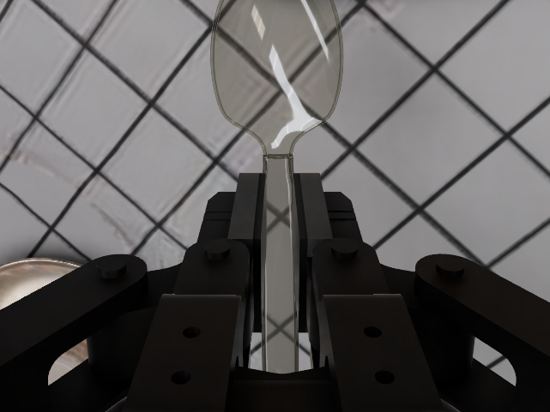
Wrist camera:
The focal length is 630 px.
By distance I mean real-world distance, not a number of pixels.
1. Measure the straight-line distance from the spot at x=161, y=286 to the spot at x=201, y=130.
About 163 millimetres
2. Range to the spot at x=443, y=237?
About 270 millimetres
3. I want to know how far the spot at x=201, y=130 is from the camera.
About 275 millimetres
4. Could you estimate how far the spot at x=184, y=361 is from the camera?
About 86 millimetres
